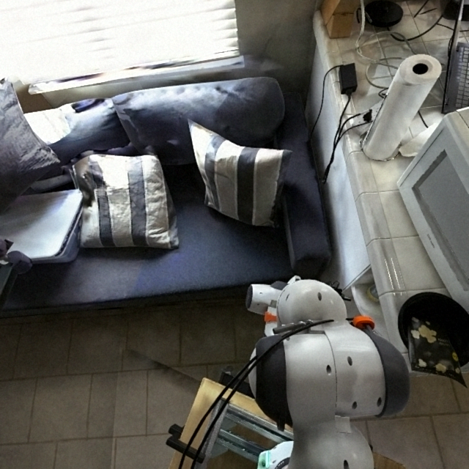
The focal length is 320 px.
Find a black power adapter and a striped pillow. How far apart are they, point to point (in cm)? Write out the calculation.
Black power adapter: at (349, 76), depth ≈ 111.9 cm
Striped pillow: at (252, 173), depth ≈ 122.7 cm
Offset across the image ≈ 46.4 cm
Depth offset = 122.7 − 111.9 = 10.8 cm
Distance = √(offset across the image² + depth offset²) = √(46.4² + 10.8²) = 47.6 cm
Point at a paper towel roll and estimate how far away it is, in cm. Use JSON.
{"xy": [404, 105], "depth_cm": 81.4}
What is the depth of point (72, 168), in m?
1.461
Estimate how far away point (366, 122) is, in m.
1.030
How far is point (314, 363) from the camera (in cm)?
41.4
